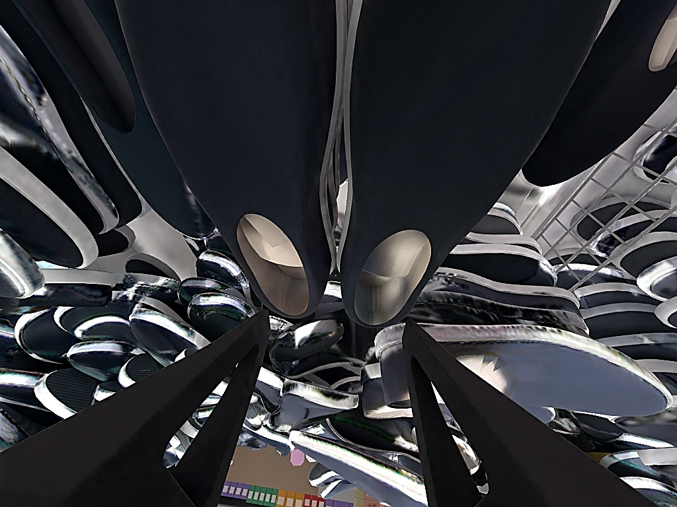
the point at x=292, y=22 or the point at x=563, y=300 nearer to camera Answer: point at x=292, y=22
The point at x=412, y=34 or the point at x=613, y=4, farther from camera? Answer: point at x=613, y=4
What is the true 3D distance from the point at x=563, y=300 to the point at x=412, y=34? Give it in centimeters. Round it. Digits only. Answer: 34
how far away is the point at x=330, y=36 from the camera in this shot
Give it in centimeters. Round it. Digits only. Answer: 9
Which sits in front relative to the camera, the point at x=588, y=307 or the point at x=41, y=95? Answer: point at x=41, y=95
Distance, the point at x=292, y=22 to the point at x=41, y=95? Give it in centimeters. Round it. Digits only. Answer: 25
